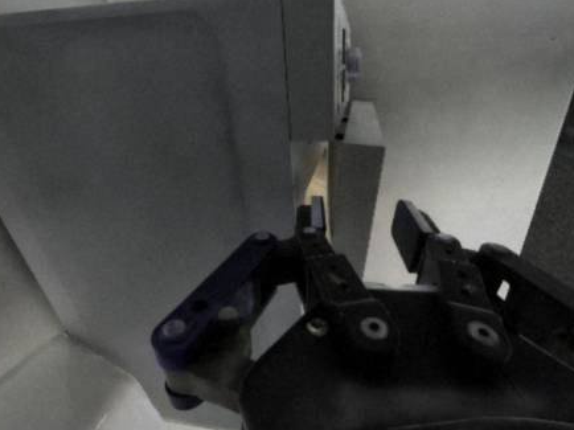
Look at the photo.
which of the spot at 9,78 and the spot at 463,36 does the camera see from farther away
the spot at 463,36
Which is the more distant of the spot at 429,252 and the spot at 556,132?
the spot at 556,132
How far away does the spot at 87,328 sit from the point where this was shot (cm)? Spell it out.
thirty-three centimetres
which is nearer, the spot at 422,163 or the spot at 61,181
the spot at 61,181
